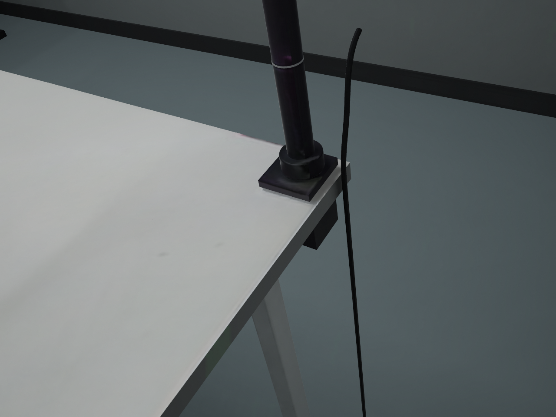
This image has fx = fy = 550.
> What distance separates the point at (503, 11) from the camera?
1.69 m
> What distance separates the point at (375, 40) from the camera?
2.00 m
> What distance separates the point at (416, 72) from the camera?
1.99 m
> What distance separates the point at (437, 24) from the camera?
1.83 m
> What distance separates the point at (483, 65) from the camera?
1.84 m
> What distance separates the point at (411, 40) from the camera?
1.92 m
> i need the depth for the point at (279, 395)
1.02 m
